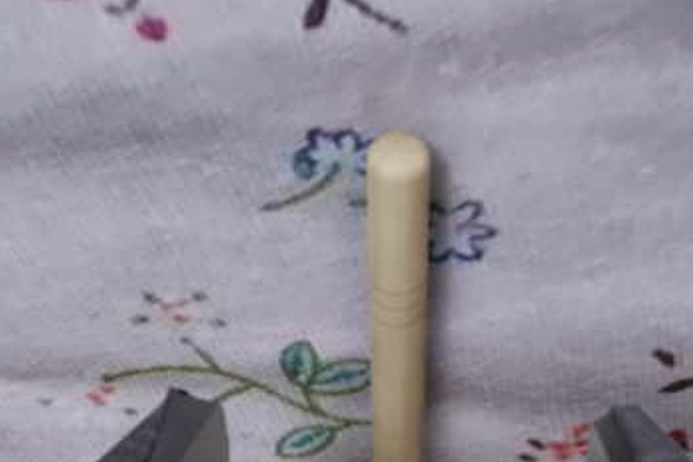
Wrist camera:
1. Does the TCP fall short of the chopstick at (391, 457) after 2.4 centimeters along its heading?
no
